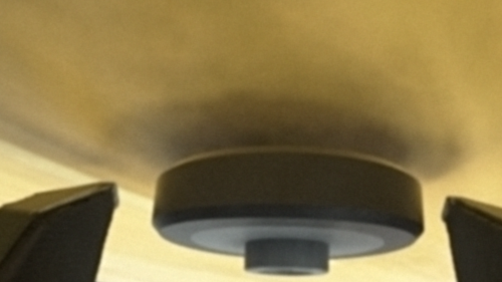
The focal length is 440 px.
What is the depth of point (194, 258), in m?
0.237
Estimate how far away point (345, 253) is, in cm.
8.4
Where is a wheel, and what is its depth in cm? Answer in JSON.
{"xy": [365, 207], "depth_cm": 5.7}
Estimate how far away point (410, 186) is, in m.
0.064
